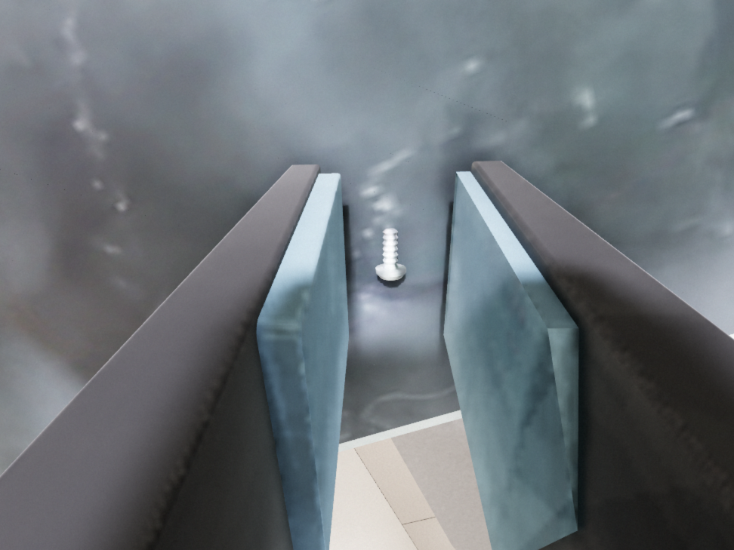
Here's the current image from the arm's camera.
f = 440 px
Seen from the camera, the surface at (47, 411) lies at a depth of 3.8 in.
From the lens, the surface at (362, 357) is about 3.5 in away.
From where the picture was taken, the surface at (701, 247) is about 3.0 in away.
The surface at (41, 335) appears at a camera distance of 3.4 in.
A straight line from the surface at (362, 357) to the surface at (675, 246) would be 2.3 in long.
